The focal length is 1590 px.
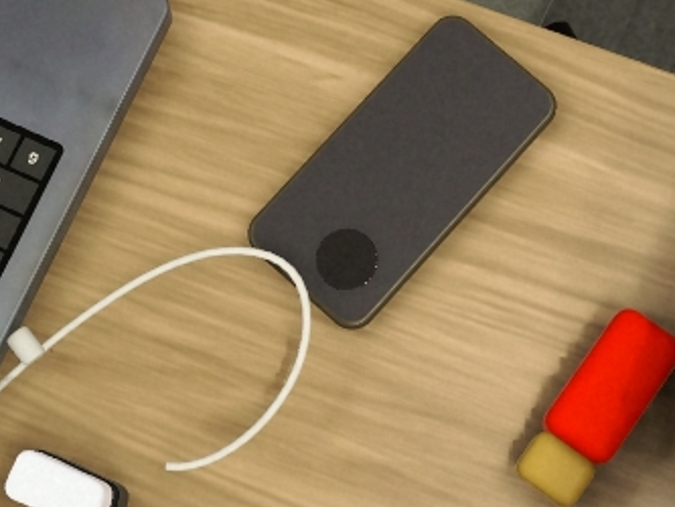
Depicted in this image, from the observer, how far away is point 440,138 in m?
0.771

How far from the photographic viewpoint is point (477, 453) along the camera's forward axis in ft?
2.469

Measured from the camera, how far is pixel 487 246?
771mm

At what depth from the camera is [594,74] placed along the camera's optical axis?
785 mm

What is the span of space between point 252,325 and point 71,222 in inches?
4.01

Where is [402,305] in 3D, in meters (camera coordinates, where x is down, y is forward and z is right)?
(0.025, 0.767, 0.031)

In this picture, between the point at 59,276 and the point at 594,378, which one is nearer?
the point at 594,378

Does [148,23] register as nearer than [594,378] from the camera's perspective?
No

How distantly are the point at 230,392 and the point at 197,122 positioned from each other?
135 millimetres

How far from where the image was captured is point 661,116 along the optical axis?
0.779 meters

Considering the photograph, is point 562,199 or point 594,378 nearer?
point 594,378

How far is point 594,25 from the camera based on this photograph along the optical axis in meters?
1.502

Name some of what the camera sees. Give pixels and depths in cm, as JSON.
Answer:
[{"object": "red block", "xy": [601, 424], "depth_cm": 71.8}, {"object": "white charging cable", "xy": [23, 337], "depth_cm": 75.7}, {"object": "phone", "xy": [475, 100], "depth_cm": 77.4}, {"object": "white adapter", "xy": [71, 501], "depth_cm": 70.1}]

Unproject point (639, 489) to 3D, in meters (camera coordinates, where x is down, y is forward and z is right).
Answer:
(0.111, 0.746, 0.142)

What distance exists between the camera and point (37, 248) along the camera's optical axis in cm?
76.2

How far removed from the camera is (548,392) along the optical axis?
0.756 m

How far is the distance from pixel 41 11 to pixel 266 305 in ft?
0.598

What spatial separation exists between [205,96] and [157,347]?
0.417 ft
